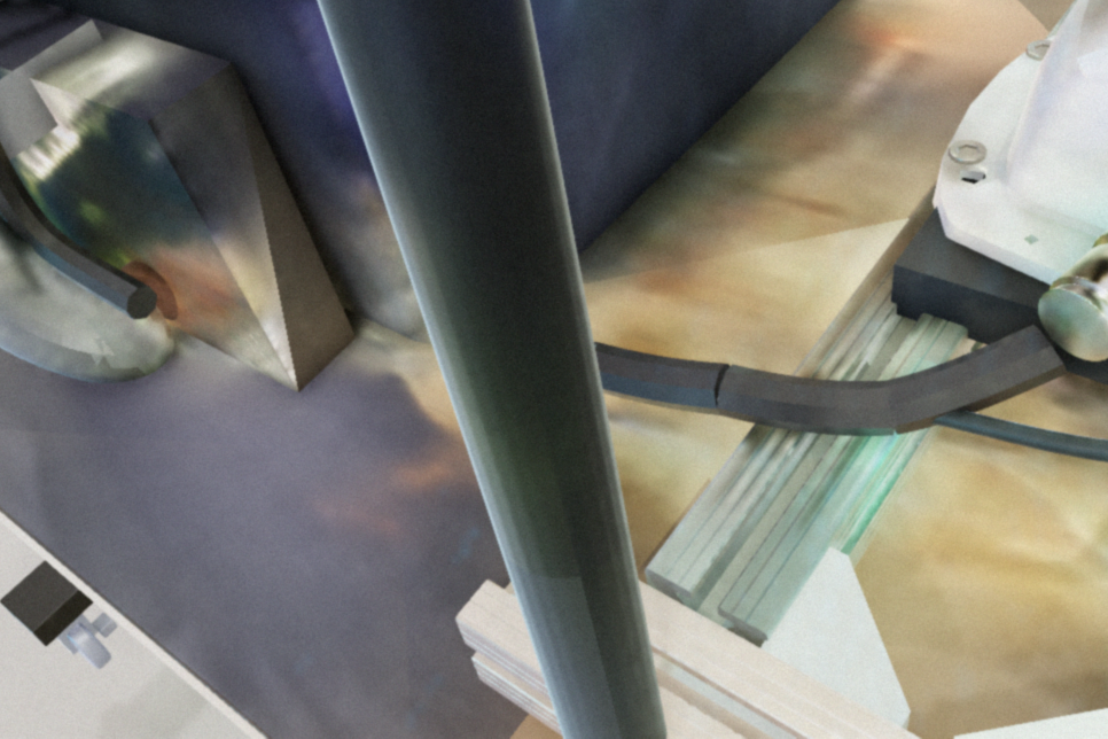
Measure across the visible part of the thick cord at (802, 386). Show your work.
Real span ≈ 12.9 cm
Opposite edges: (606, 394), (1059, 376)
Span in pixels = √((1059 - 606)² + (394 - 376)²) = 453 px
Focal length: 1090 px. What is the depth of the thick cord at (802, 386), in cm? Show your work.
Distance from the camera = focal length × real span / span in pixels = 1090 × 12.9 / 453 = 31.0 cm
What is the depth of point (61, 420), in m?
0.443
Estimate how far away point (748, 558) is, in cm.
31.1
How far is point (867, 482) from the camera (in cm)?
30.9
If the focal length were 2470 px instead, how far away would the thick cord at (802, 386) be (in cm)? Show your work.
Distance from the camera = focal length × real span / span in pixels = 2470 × 12.9 / 453 = 70.3 cm
